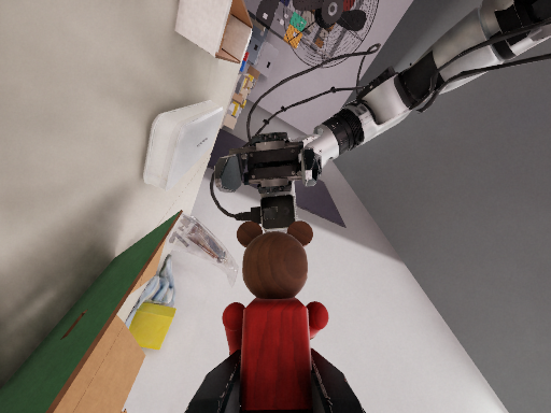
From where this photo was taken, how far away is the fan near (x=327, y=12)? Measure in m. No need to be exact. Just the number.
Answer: 0.94
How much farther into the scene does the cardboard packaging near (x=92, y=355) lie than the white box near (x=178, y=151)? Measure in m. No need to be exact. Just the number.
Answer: 0.07
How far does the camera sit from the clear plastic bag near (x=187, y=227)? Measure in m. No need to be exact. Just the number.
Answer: 0.59
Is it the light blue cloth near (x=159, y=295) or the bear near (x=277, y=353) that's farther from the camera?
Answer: light blue cloth
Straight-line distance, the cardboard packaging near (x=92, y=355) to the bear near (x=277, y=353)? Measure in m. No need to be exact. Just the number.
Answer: 0.37
